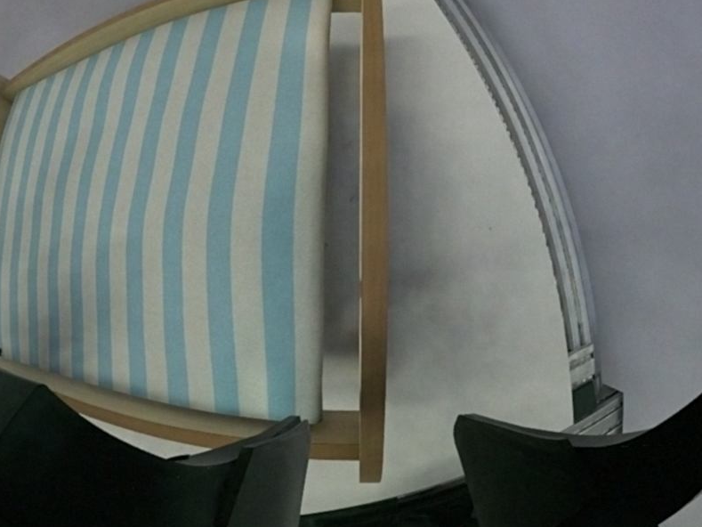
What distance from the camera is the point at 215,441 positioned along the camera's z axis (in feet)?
0.519

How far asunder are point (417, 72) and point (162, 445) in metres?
0.518

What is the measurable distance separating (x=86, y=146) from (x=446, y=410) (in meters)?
0.439

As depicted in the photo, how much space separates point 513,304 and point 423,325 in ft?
0.317

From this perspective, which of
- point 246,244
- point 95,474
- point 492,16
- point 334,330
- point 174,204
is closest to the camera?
point 95,474

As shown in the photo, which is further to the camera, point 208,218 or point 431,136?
point 431,136

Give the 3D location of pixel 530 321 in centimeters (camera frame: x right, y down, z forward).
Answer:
(18.5, 5.8, 28.6)

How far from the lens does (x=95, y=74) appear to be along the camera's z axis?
0.686ft

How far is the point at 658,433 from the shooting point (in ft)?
0.095

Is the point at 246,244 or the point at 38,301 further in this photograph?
the point at 38,301

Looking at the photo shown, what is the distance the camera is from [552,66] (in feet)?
0.871

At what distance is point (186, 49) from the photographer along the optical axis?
0.670 ft

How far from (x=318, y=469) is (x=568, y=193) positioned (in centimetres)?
44.1

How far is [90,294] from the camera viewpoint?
0.658ft

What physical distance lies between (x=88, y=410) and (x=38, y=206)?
8.36 inches

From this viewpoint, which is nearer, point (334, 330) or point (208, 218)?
point (208, 218)

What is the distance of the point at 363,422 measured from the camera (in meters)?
0.135

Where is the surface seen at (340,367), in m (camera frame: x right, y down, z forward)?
(-0.010, 0.098, 0.288)

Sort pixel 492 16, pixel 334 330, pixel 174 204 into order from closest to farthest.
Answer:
pixel 174 204, pixel 334 330, pixel 492 16

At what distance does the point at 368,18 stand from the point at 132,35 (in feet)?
0.834

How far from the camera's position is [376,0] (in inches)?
5.72

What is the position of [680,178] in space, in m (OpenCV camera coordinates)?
(0.280, -0.079, 0.158)

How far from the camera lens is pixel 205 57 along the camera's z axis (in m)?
0.203
